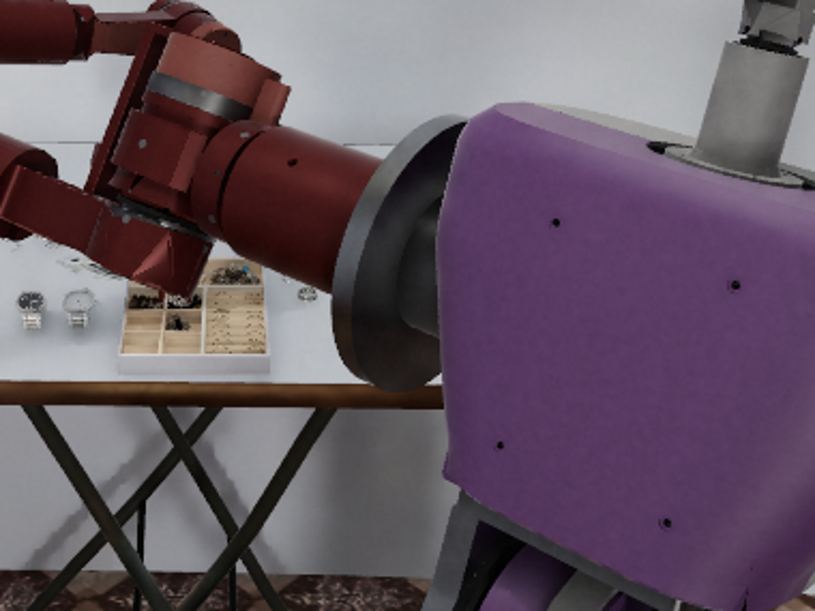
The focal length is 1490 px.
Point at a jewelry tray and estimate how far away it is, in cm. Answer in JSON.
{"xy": [198, 359], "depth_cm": 151.1}
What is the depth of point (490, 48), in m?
1.98
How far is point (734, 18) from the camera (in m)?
1.94
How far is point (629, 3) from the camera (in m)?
1.94
